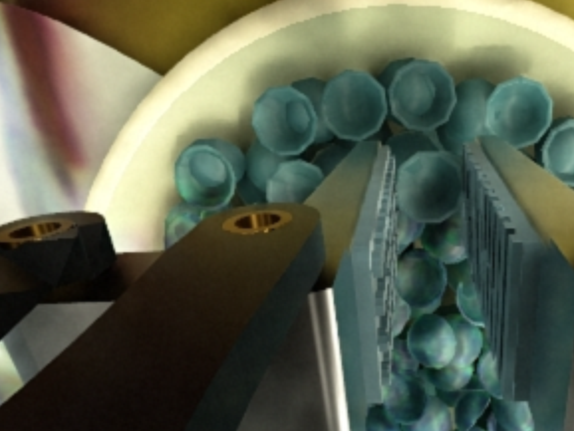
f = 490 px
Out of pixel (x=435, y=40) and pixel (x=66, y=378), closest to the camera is pixel (x=66, y=378).
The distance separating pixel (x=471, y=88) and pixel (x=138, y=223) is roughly 9 cm.
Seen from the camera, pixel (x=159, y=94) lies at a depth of 13 cm.
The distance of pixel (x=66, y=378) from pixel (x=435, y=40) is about 11 cm.
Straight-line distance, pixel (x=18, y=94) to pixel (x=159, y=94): 5 cm.
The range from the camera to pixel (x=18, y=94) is 16 cm.
